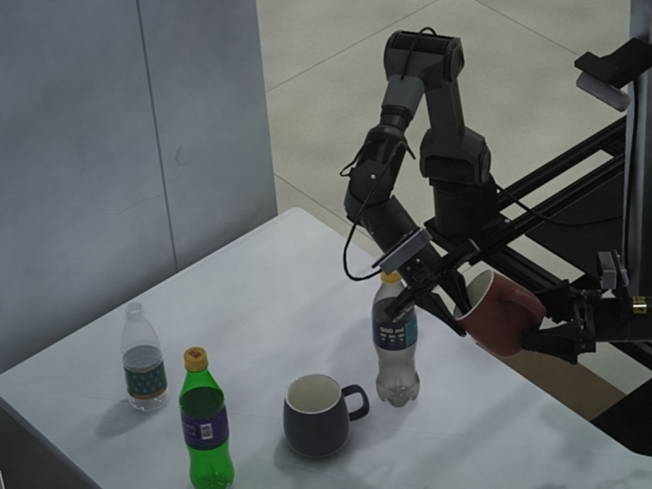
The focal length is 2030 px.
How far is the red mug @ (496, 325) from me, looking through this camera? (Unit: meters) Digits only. 2.54
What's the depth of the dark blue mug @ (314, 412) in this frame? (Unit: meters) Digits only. 2.75
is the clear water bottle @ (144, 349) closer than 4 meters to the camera Yes.
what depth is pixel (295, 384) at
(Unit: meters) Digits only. 2.81
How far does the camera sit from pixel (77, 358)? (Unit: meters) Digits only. 3.00
